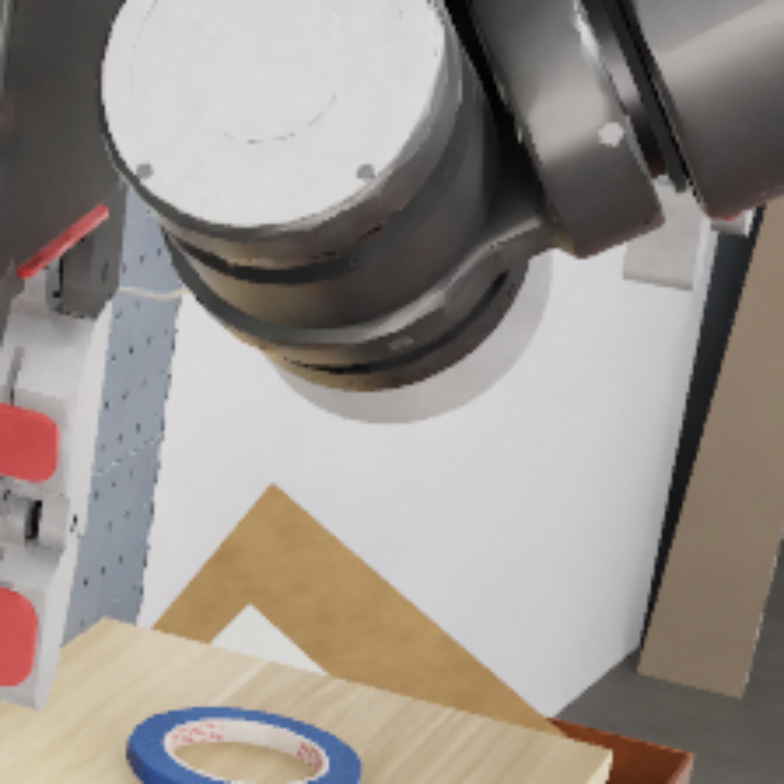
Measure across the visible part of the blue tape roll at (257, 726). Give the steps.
Real span ≈ 11.6 cm
Edges: (126, 754), (360, 772)
Apparent span = √((360 - 126)² + (772 - 754)²) = 235 px
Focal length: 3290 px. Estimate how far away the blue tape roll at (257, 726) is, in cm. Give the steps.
Depth = focal length × real span / apparent span = 3290 × 11.6 / 235 = 162.4 cm
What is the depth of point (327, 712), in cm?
173.0
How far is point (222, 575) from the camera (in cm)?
251.8
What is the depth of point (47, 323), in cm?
88.7
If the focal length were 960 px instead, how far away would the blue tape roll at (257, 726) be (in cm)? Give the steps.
Depth = focal length × real span / apparent span = 960 × 11.6 / 235 = 47.4 cm
